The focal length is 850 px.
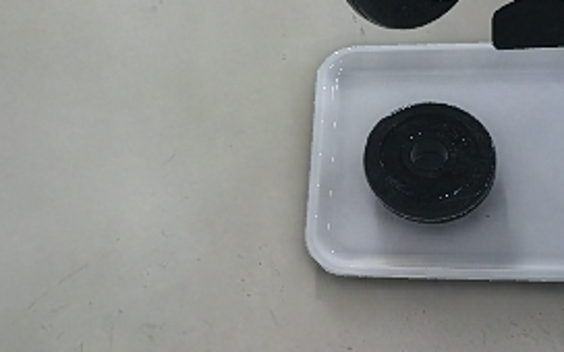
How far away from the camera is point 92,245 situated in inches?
25.45

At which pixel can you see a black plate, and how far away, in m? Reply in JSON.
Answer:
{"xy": [421, 191], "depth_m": 0.597}

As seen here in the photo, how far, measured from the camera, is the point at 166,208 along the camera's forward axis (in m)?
0.654

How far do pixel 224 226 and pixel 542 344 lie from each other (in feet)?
0.788

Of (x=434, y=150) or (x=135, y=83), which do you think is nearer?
(x=434, y=150)

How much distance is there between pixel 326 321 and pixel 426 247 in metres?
0.089

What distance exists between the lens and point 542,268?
0.576 metres

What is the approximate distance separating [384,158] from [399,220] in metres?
0.047

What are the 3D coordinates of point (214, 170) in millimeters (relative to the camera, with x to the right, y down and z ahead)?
(-53, -4, 665)

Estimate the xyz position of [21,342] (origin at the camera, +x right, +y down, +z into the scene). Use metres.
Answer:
(-0.189, 0.121, 0.614)

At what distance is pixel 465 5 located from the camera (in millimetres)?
712

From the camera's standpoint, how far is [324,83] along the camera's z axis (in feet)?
2.210

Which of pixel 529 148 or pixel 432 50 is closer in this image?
pixel 529 148

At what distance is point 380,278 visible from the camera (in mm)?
602

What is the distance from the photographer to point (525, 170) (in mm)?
623

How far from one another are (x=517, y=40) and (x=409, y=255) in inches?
8.89

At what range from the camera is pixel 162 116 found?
2.287 feet
